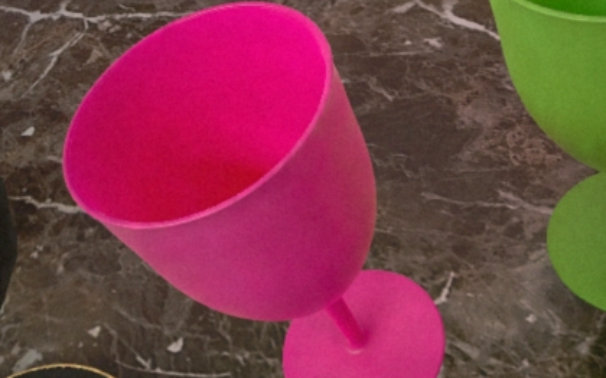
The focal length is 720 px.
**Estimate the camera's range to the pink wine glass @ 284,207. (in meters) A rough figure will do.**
0.19 meters

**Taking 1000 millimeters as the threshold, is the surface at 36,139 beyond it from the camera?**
No

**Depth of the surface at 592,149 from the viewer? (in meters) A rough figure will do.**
0.21 meters

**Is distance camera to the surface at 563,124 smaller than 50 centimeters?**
Yes

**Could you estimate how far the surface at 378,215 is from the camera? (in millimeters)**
364 millimeters

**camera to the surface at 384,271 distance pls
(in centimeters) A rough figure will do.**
34 centimeters

